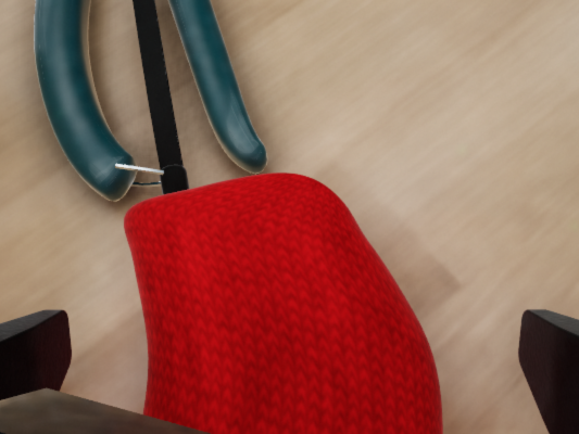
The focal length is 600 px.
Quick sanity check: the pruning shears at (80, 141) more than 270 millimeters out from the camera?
No

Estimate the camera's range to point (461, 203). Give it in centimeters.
16.2 centimeters

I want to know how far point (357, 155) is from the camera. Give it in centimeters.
16.7 centimeters

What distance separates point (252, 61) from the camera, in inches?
7.1 inches

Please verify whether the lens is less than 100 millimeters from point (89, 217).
No

